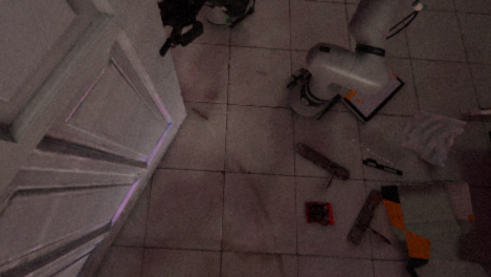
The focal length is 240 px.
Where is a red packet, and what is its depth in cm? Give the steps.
Location: (317, 210)
Endpoints: (304, 214), (332, 214)
Span in pixels = 332 - 304 = 28 px
Actual span ≈ 11.6 cm
Distance = focal length × actual span / span in pixels = 240 × 11.6 / 28 = 99.4 cm
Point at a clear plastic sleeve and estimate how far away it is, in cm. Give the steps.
Location: (386, 149)
Endpoints: (344, 125), (401, 160)
Span in pixels = √((401 - 344)² + (160 - 125)²) = 67 px
Actual span ≈ 28.6 cm
Distance = focal length × actual span / span in pixels = 240 × 28.6 / 67 = 102.4 cm
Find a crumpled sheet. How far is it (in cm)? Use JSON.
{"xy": [442, 129], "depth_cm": 106.4}
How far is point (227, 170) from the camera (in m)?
1.041
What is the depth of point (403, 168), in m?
1.077
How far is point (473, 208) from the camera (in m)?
1.045
